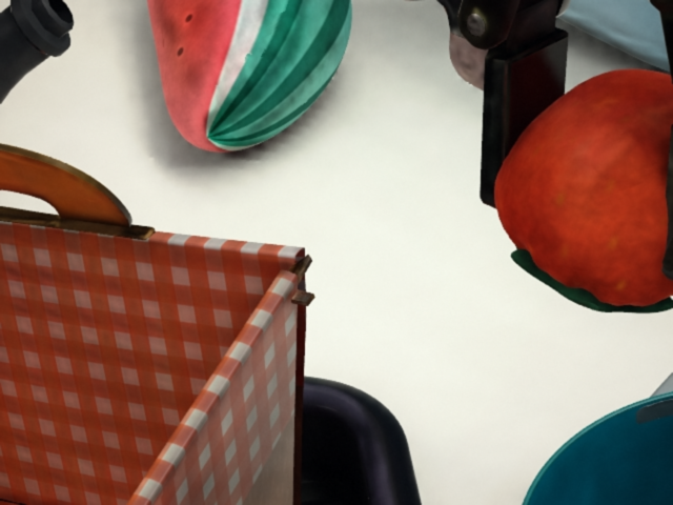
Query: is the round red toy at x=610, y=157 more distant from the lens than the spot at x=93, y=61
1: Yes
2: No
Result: 2
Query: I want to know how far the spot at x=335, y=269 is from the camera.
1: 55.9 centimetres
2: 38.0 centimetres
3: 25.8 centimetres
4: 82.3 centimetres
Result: 4
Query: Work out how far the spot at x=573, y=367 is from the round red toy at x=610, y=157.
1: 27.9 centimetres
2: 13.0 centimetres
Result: 1
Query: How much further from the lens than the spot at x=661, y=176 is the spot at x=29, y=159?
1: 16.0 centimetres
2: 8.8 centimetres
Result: 2
